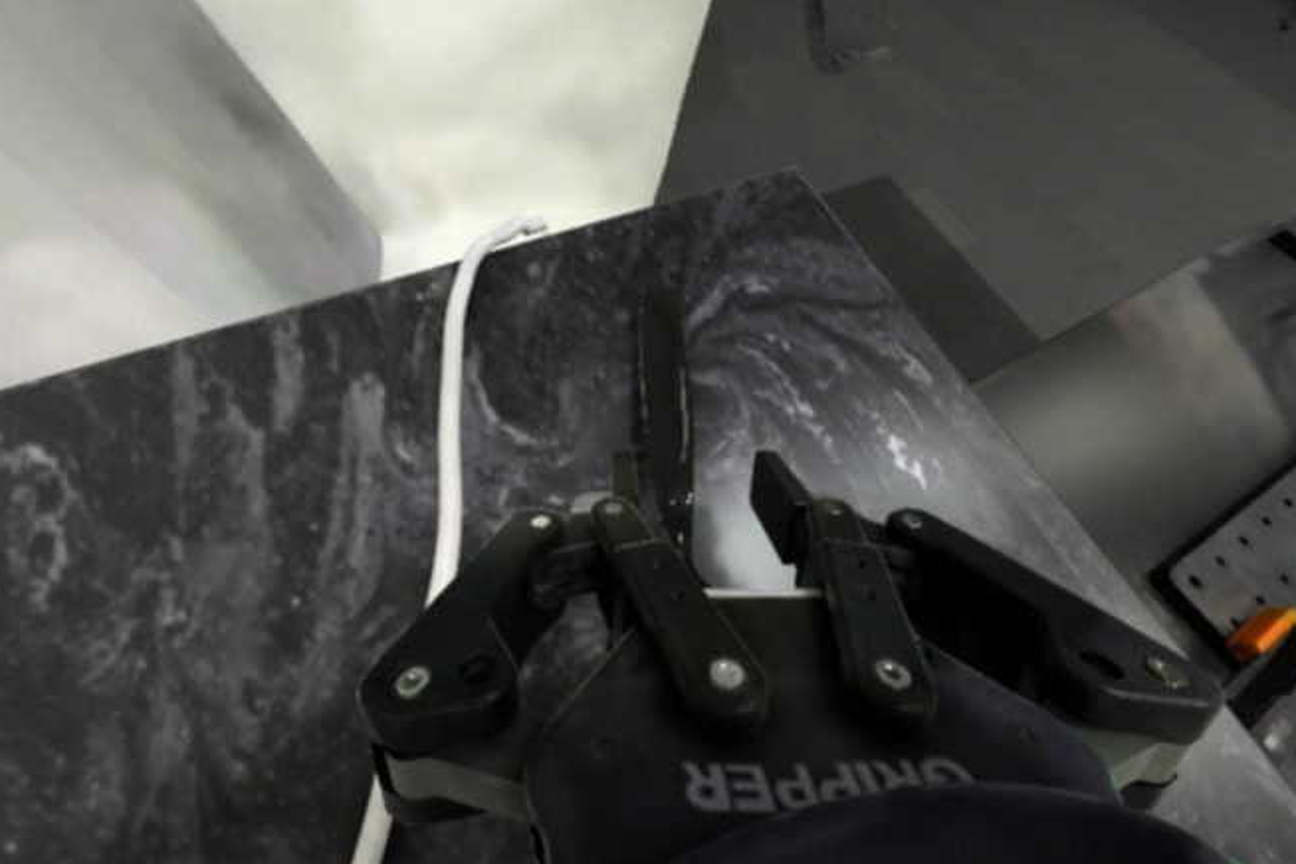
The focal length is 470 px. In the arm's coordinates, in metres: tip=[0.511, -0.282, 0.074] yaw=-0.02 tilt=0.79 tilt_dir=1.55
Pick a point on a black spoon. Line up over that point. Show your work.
Black spoon: pixel (666, 446)
Spot straight below the gripper: (684, 483)
Gap right in the image ~ -0.005 m
Gap up in the image ~ 0.018 m
Image right, in the arm's axes = (cos(yaw), sin(yaw)) = (cos(-0.02), sin(-0.02)) = (1.000, -0.020)
Image up, in the arm's axes = (-sin(yaw), cos(yaw)) = (0.020, 1.000)
Move = gap right * image right + gap up * image up = -0.005 * (1.000, -0.020) + 0.018 * (0.020, 1.000) = (-0.005, 0.018) m
Goal = tip + move = (0.511, -0.282) + (-0.005, 0.018) = (0.506, -0.264) m
Distance to move = sqrt((-0.005)**2 + 0.018**2) = 0.019 m
Lined up before the move (within 0.02 m)? 0.019 < 0.02, so yes
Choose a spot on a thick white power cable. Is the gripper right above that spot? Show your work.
Thick white power cable: pixel (446, 403)
Spot straight below the gripper: (684, 483)
Gap right in the image ~ -0.097 m
Gap up in the image ~ 0.036 m
Image right, in the arm's axes = (cos(yaw), sin(yaw)) = (cos(-0.02), sin(-0.02)) = (1.000, -0.020)
Image up, in the arm's axes = (-sin(yaw), cos(yaw)) = (0.020, 1.000)
Move = gap right * image right + gap up * image up = -0.097 * (1.000, -0.020) + 0.036 * (0.020, 1.000) = (-0.096, 0.038) m
Goal = tip + move = (0.511, -0.282) + (-0.096, 0.038) = (0.415, -0.244) m
Distance to move = sqrt((-0.096)**2 + 0.038**2) = 0.103 m
Lined up (within 0.02 m)? 0.103 >= 0.02, so no
